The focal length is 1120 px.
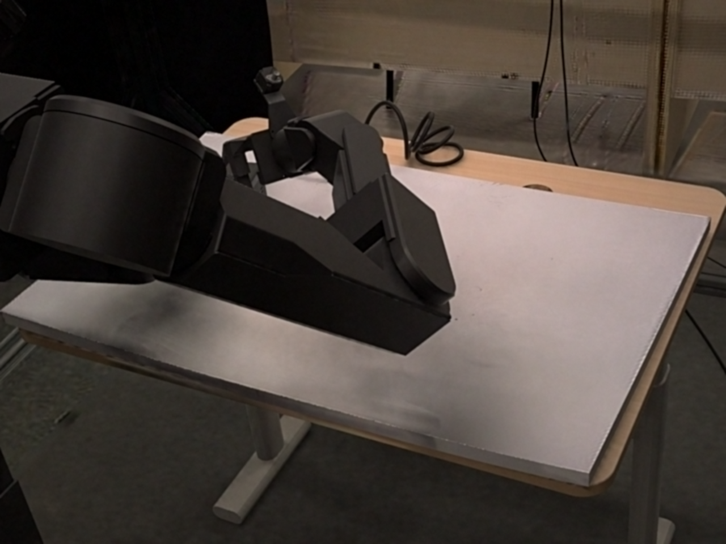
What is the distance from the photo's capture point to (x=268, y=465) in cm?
208.5

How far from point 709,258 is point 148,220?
194.7cm

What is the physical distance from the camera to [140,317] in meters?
1.432

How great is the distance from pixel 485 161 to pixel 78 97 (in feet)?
3.216

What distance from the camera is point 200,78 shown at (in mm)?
2877

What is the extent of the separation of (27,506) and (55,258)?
0.370 metres

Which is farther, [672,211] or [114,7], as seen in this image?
[114,7]

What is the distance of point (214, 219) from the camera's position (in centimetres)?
86.8

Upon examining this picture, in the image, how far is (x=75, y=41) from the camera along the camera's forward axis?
292.0cm

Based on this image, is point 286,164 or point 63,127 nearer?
point 63,127

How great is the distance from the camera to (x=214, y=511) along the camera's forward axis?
203.0 cm

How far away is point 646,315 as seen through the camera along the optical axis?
4.352 ft

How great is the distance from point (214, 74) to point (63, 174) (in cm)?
210.9

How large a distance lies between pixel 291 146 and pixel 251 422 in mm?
822

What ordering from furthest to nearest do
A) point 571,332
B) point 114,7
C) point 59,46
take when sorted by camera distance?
point 59,46 → point 114,7 → point 571,332

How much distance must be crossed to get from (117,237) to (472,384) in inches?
23.16

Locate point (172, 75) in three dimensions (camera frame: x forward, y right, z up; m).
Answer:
(2.930, -0.497, 0.512)

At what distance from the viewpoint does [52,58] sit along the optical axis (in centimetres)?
289.4

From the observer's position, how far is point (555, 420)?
3.939 feet

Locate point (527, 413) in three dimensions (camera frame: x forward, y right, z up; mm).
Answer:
(1216, 178, -154)

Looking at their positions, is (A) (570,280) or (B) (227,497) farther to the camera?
(B) (227,497)

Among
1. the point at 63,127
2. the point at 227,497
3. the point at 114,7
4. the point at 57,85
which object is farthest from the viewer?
the point at 114,7

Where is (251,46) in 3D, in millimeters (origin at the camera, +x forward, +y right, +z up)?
(2675, -265, 538)
